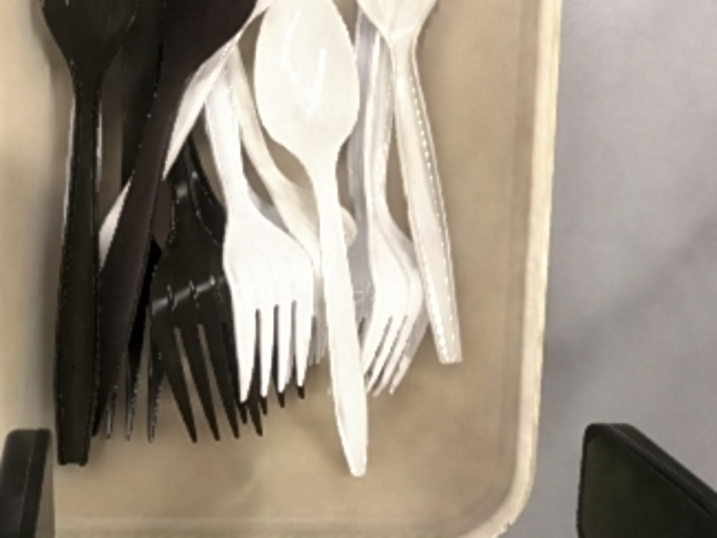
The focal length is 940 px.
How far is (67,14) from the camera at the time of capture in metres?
0.237

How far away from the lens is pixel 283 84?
0.282m

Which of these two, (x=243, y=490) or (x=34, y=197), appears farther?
(x=243, y=490)

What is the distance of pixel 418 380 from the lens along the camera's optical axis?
0.303 metres

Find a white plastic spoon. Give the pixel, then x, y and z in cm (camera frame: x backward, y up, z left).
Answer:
[309,45], at (-28.1, 6.7, 1.5)

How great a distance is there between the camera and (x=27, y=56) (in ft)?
0.800

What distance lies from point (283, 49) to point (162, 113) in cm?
4.8

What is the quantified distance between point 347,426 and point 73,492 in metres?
0.081

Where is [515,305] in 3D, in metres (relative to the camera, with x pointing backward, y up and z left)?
(-0.267, -0.008, -0.038)

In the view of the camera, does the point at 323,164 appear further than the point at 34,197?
Yes

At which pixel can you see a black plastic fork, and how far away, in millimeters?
(82, 9), 237 millimeters

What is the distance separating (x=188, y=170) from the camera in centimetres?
26.9

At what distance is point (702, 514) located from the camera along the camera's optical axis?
14.0cm

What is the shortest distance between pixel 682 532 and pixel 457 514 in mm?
141

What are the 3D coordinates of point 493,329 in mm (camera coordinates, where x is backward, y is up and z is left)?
(-276, -15, -33)

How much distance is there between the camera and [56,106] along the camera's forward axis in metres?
0.263

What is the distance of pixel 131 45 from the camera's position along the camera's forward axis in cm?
25.6

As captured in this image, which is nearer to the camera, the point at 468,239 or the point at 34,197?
the point at 34,197

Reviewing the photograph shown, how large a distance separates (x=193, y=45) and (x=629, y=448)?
155mm
